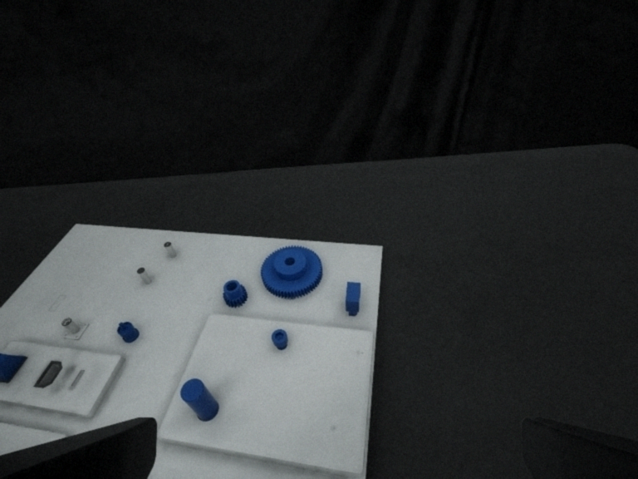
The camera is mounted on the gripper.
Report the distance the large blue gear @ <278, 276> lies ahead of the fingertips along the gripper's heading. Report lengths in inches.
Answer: About 10.8 inches.
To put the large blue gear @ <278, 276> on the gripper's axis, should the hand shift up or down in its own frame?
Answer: Up.
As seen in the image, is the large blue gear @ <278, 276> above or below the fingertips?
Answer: Above.
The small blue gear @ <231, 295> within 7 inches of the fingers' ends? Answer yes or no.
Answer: No.
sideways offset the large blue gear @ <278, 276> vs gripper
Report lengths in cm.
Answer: Left by 4.5 centimetres.
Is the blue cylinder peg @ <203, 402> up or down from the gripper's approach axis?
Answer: Down.
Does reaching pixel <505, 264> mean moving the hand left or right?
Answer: Right.
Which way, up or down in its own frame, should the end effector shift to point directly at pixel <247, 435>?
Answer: Down.
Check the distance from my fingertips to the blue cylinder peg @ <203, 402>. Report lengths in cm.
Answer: About 19.9 centimetres.
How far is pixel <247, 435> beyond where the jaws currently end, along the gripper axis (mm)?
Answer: About 181 millimetres.
